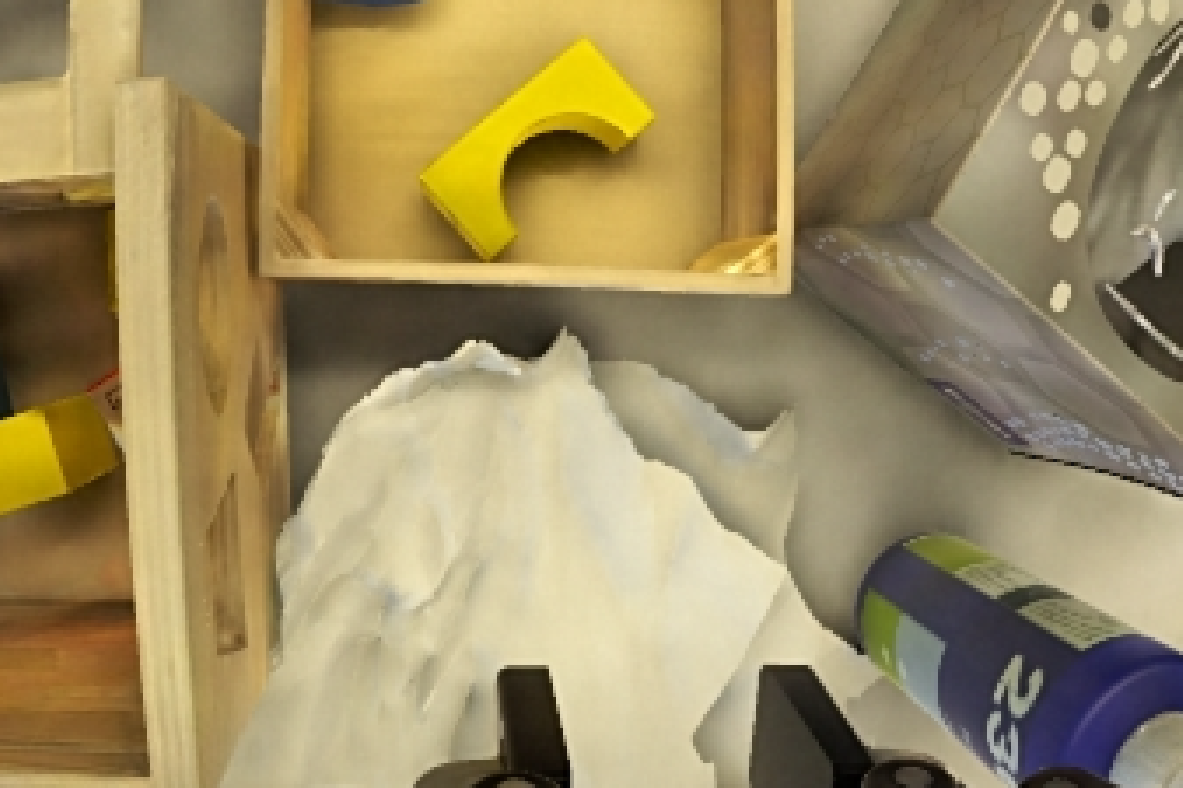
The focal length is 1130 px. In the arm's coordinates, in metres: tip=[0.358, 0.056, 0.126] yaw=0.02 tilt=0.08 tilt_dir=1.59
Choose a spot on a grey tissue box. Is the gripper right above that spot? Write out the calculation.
Grey tissue box: at (1069, 173)
Going straight down, the gripper lands at: (555, 519)
Error right in the picture ~ 0.093 m
Error up in the picture ~ 0.093 m
Picture right, in the arm's axes = (cos(yaw), sin(yaw)) = (cos(0.02), sin(0.02)) = (1.000, 0.020)
Picture up, in the arm's axes = (-sin(yaw), cos(yaw)) = (-0.020, 1.000)
Move = error right * picture right + error up * picture up = 0.093 * (1.000, 0.020) + 0.093 * (-0.020, 1.000) = (0.091, 0.095) m
Target = tip + move = (0.358, 0.056) + (0.091, 0.095) = (0.449, 0.151) m
Distance to move = sqrt(0.091**2 + 0.095**2) = 0.132 m
Lined up (within 0.02 m)? 0.132 >= 0.02, so no
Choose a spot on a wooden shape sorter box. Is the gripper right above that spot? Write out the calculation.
Wooden shape sorter box: at (127, 583)
Going straight down, the gripper lands at: (555, 519)
Error right in the picture ~ -0.130 m
Error up in the picture ~ -0.022 m
Picture right, in the arm's axes = (cos(yaw), sin(yaw)) = (cos(0.02), sin(0.02)) = (1.000, 0.020)
Picture up, in the arm's axes = (-sin(yaw), cos(yaw)) = (-0.020, 1.000)
Move = error right * picture right + error up * picture up = -0.130 * (1.000, 0.020) + (-0.022) * (-0.020, 1.000) = (-0.130, -0.025) m
Target = tip + move = (0.358, 0.056) + (-0.130, -0.025) = (0.228, 0.031) m
Distance to move = sqrt((-0.130)**2 + (-0.025)**2) = 0.132 m
Lined up (within 0.02 m)? 0.132 >= 0.02, so no
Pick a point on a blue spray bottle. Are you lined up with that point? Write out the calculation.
Blue spray bottle: at (1044, 698)
Going straight down, the gripper lands at: (555, 519)
Error right in the picture ~ 0.102 m
Error up in the picture ~ -0.020 m
Picture right, in the arm's axes = (cos(yaw), sin(yaw)) = (cos(0.02), sin(0.02)) = (1.000, 0.020)
Picture up, in the arm's axes = (-sin(yaw), cos(yaw)) = (-0.020, 1.000)
Move = error right * picture right + error up * picture up = 0.102 * (1.000, 0.020) + (-0.020) * (-0.020, 1.000) = (0.102, -0.018) m
Target = tip + move = (0.358, 0.056) + (0.102, -0.018) = (0.460, 0.038) m
Distance to move = sqrt(0.102**2 + (-0.018)**2) = 0.104 m
Lined up (within 0.02 m)? 0.104 >= 0.02, so no
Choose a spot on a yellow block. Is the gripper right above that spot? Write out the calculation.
Yellow block: at (586, 99)
Going straight down, the gripper lands at: (555, 519)
Error right in the picture ~ 0.005 m
Error up in the picture ~ 0.118 m
Picture right, in the arm's axes = (cos(yaw), sin(yaw)) = (cos(0.02), sin(0.02)) = (1.000, 0.020)
Picture up, in the arm's axes = (-sin(yaw), cos(yaw)) = (-0.020, 1.000)
Move = error right * picture right + error up * picture up = 0.005 * (1.000, 0.020) + 0.118 * (-0.020, 1.000) = (0.003, 0.118) m
Target = tip + move = (0.358, 0.056) + (0.003, 0.118) = (0.361, 0.174) m
Distance to move = sqrt(0.003**2 + 0.118**2) = 0.118 m
Lined up (within 0.02 m)? 0.118 >= 0.02, so no
